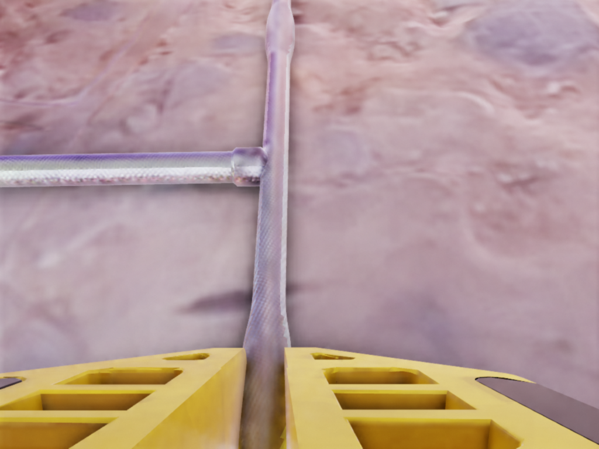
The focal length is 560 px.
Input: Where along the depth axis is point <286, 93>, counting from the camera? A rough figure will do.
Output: About 14 cm.
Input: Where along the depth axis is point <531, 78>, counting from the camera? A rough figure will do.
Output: About 15 cm.
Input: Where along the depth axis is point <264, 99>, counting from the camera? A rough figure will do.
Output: About 14 cm.
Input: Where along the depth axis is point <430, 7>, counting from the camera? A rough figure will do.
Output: About 17 cm.
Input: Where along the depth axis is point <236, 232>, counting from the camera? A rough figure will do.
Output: About 12 cm.
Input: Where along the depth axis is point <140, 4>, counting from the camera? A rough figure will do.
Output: About 18 cm.
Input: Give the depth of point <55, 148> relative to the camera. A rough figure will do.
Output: About 13 cm.
